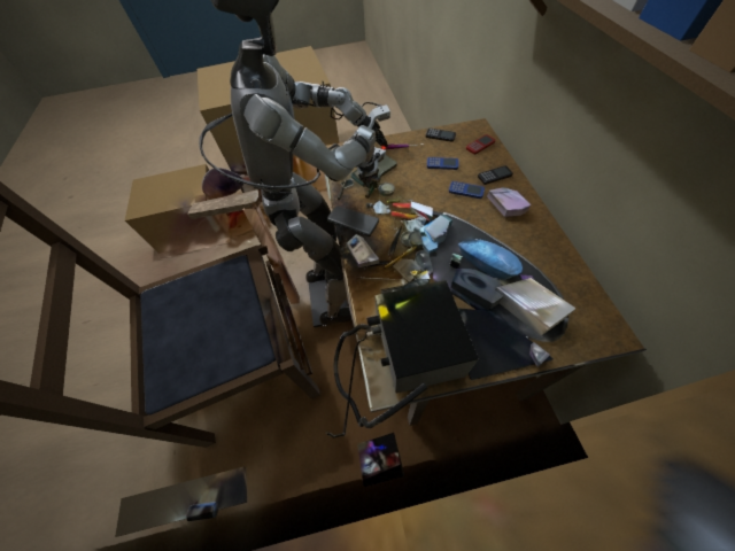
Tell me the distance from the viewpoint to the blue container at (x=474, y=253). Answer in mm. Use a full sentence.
The z-distance from the camera to the blue container at (x=474, y=253) is 874 mm.

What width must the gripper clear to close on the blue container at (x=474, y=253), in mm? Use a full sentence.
To grasp the blue container at (x=474, y=253), the gripper must open about 80 mm.

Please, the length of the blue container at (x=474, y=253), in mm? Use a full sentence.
In real life, the blue container at (x=474, y=253) is about 173 mm long.

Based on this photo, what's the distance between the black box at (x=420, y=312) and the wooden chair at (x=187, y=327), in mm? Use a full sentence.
The estimated distance from the wooden chair at (x=187, y=327) to the black box at (x=420, y=312) is 861 mm.

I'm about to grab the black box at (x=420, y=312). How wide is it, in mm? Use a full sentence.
The width of the black box at (x=420, y=312) is 180 mm.

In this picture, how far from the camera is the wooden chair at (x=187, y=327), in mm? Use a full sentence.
The camera is separated from the wooden chair at (x=187, y=327) by 1124 mm.

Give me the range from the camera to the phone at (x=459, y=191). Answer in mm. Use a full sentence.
The phone at (x=459, y=191) has a depth from the camera of 1068 mm.

